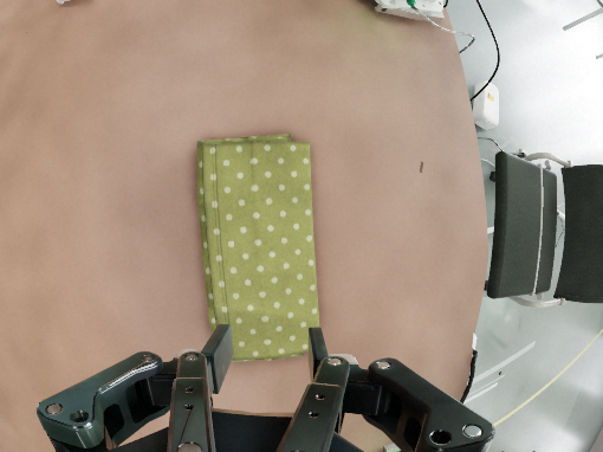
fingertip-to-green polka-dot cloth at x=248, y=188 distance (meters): 0.25
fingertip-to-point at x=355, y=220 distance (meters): 0.30
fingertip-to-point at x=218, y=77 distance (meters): 0.37
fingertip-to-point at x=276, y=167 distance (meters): 0.27
